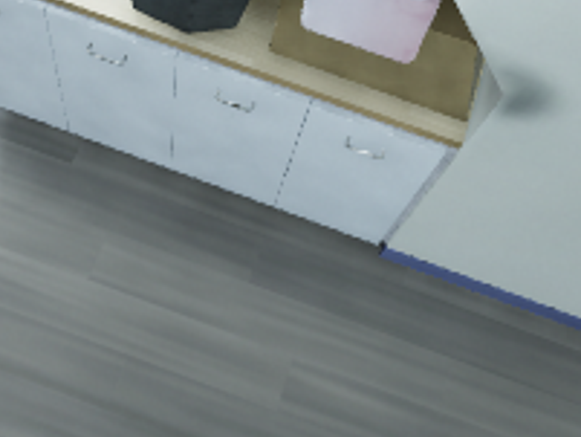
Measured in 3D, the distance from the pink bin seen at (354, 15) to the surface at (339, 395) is 146 centimeters.
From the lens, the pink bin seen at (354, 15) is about 173 centimeters away.
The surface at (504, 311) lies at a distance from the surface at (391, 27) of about 154 centimeters.
